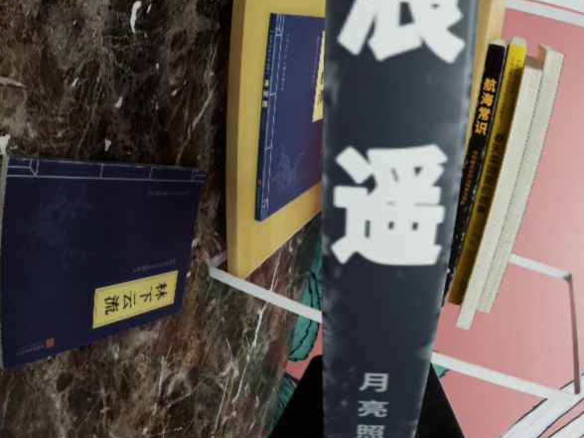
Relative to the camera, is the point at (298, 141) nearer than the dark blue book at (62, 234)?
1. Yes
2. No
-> 2. No
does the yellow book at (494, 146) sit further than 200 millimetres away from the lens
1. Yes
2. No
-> 1. Yes
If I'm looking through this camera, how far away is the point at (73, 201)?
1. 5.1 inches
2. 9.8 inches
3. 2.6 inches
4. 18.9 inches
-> 2. 9.8 inches
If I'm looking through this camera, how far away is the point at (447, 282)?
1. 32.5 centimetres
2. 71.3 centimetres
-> 1. 32.5 centimetres
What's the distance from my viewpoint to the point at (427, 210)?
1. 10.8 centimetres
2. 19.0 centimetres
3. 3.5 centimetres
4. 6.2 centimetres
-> 3. 3.5 centimetres
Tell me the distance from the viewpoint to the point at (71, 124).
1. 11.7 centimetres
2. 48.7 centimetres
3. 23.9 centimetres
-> 3. 23.9 centimetres
